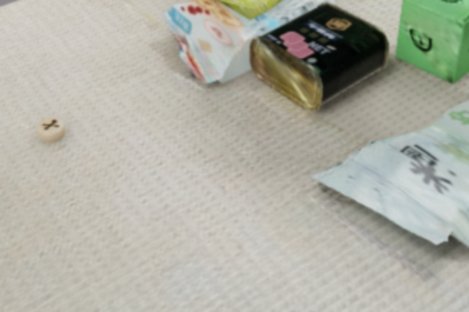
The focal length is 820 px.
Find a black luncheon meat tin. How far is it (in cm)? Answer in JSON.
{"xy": [334, 40], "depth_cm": 74.4}
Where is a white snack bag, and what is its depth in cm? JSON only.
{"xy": [418, 184], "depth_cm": 62.0}
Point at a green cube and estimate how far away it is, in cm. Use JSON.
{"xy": [453, 46], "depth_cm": 74.1}
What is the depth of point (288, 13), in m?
0.81
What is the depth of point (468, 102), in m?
0.71
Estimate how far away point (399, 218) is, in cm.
59.6
